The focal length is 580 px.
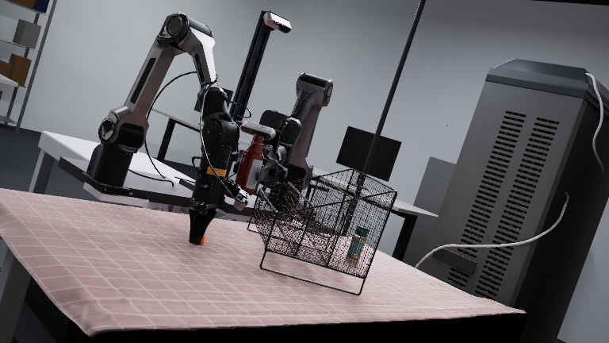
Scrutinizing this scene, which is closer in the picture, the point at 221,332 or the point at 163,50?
the point at 221,332

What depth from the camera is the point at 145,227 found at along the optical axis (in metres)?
1.207

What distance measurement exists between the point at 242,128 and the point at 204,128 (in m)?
0.231

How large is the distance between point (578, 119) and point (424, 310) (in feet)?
2.781

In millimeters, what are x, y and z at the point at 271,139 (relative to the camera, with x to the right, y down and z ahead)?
(-81, -79, 1422)

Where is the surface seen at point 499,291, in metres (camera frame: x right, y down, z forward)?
(0.604, 0.371, 1.781)

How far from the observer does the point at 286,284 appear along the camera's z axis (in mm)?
1132

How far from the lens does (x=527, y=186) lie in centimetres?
177.9

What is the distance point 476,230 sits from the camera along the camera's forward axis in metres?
1.870

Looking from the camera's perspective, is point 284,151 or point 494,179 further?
point 494,179

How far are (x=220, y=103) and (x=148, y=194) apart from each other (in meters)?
0.358

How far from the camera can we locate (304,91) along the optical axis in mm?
1616

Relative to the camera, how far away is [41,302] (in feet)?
5.761

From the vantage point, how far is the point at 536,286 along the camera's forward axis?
1.863m

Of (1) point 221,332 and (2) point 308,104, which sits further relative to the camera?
(2) point 308,104

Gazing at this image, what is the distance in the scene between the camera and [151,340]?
72.4cm

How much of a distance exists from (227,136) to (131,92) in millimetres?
299
